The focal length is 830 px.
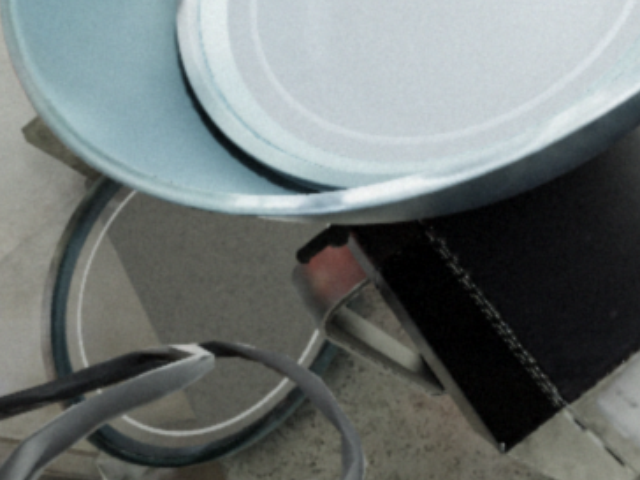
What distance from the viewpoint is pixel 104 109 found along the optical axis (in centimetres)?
30.4

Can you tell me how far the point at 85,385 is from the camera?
26.9 centimetres

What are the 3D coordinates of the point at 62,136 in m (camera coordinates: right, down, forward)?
(-0.080, -0.033, 0.263)

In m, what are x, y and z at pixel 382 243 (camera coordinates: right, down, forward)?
(0.026, 0.001, 0.346)

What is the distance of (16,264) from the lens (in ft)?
2.87

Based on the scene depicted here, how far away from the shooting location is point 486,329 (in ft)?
1.03

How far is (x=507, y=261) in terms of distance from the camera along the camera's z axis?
0.32 metres

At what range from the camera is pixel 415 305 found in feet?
1.09

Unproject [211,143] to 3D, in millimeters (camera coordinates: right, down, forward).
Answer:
(-42, -39, 330)

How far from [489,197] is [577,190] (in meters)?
0.10

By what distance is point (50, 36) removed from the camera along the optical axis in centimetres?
31.0

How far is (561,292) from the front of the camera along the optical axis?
12.11 inches

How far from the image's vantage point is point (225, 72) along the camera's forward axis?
1.147ft
